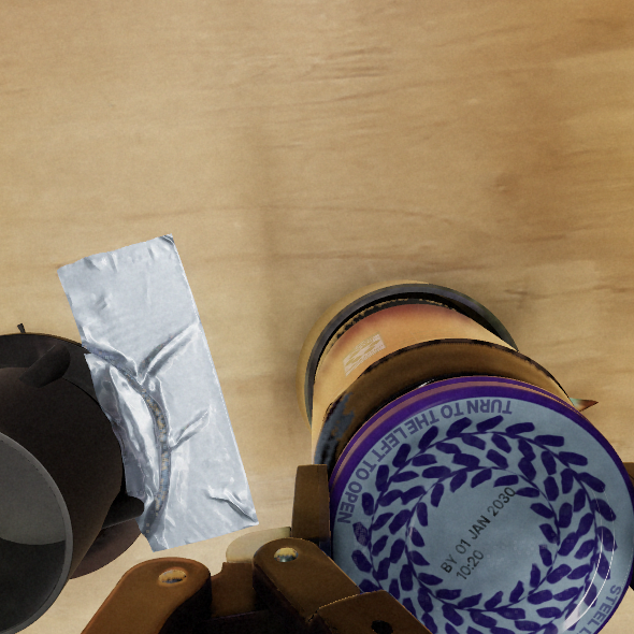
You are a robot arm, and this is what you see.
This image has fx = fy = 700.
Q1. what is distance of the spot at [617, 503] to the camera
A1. 140 millimeters

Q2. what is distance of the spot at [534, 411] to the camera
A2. 138 millimeters

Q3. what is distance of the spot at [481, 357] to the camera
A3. 163 millimeters

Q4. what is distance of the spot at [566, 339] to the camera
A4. 277 millimeters

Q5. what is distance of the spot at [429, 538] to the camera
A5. 143 millimeters

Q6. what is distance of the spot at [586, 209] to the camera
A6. 269 millimeters

